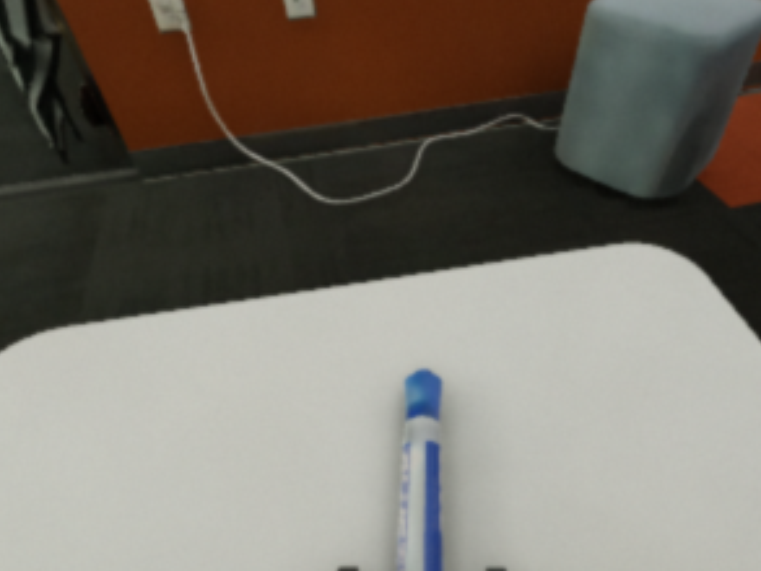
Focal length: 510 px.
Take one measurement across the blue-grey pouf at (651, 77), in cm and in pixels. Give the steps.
True size ≈ 44.5 cm
Edges: (577, 49), (732, 109)
Apparent size = √((732 − 577)² + (109 − 49)²) = 166 px
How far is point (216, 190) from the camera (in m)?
1.49
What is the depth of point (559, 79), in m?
1.70
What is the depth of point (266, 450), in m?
0.24
